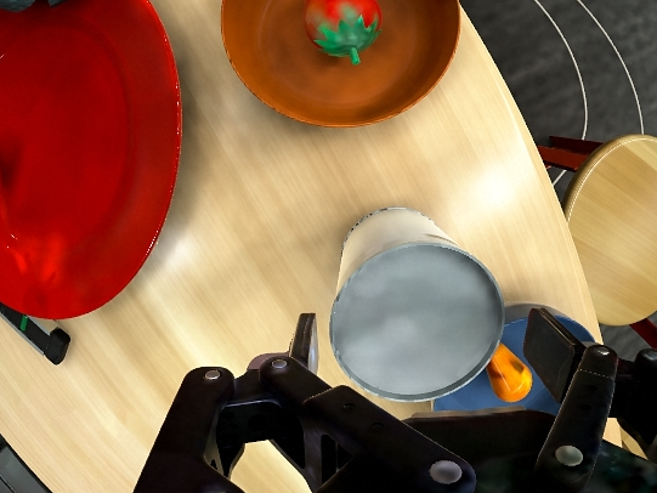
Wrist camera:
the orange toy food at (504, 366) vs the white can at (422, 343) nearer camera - the white can
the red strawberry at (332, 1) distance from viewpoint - 16.7cm
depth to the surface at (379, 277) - 15.7cm
